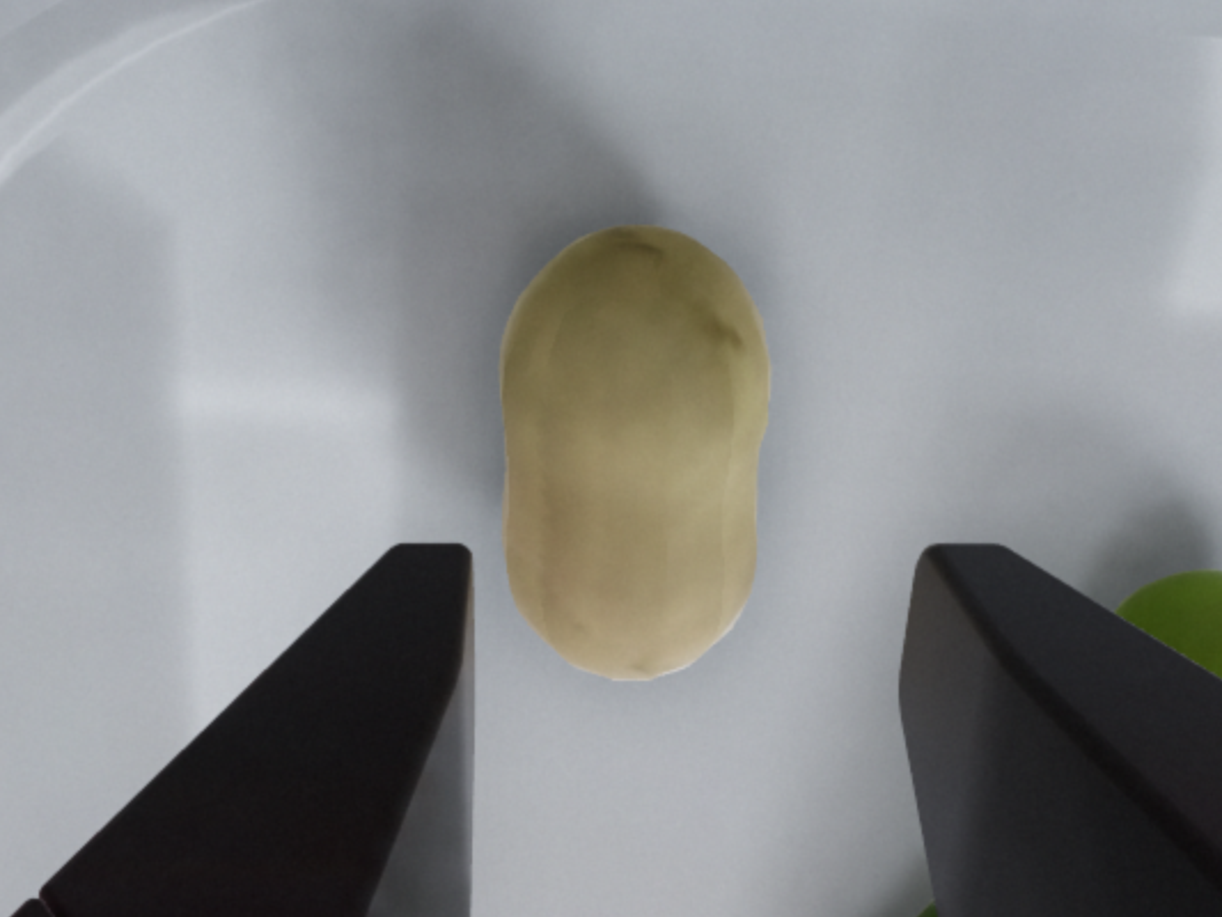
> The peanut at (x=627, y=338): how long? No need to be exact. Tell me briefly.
I make the peanut at (x=627, y=338) about 3 centimeters.
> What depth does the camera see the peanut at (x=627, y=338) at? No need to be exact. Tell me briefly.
About 9 centimeters.
